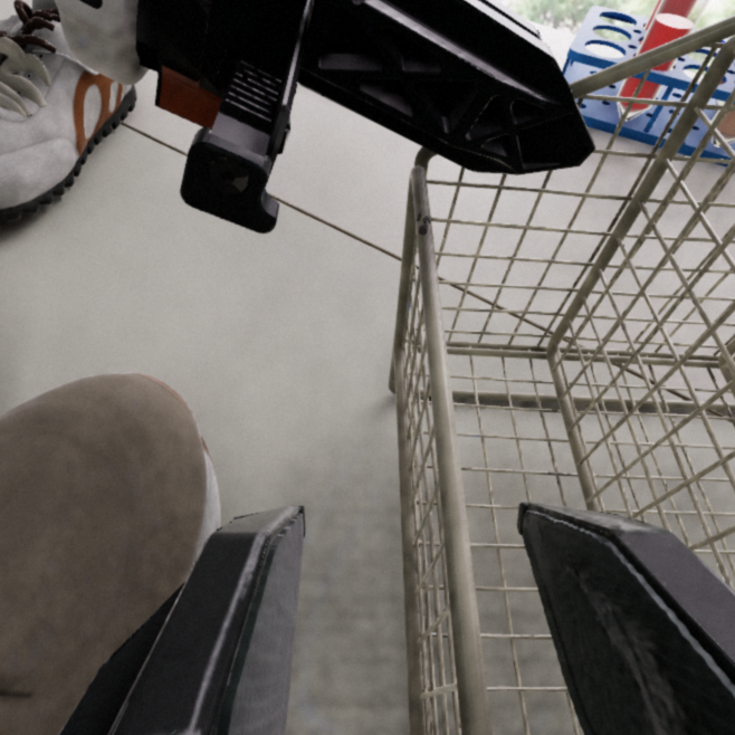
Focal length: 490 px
<question>Is it more than 12 centimetres from the camera to the wire basket at x=458, y=549?
[A] Yes [B] No</question>
<answer>[B]</answer>
<question>between the surface at x=193, y=312 and the surface at x=463, y=152 which is further from camera
[A] the surface at x=463, y=152 [B] the surface at x=193, y=312</question>
<answer>[B]</answer>
<question>Looking at this photo, what's the depth of the surface at x=420, y=422?
[A] 2.8 centimetres [B] 13.6 centimetres [C] 6.2 centimetres</question>
<answer>[B]</answer>
<question>How far off is the surface at x=407, y=240 from the wire basket at x=458, y=549?
[A] 18.9 centimetres [B] 5.7 centimetres [C] 10.4 centimetres</question>
<answer>[C]</answer>
<question>I want to know how far the surface at x=463, y=152 is from the surface at x=318, y=227.
[A] 32.9 centimetres [B] 59.1 centimetres [C] 18.3 centimetres [D] 106.2 centimetres</question>
<answer>[C]</answer>
